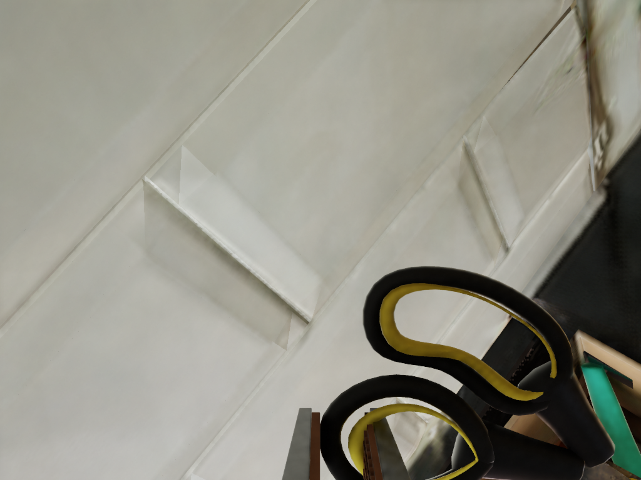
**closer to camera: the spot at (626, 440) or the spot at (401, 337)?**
That would be the spot at (401, 337).

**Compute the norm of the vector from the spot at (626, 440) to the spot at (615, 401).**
I get 2.4 cm.

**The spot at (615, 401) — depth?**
About 28.9 cm from the camera.

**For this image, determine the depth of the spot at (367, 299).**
Approximately 16.9 cm.

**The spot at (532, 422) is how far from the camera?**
I'd estimate 28.5 cm.

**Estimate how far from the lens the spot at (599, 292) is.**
Roughly 30.6 cm.

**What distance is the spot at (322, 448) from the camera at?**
About 17.3 cm.

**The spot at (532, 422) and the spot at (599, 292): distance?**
About 9.1 cm.

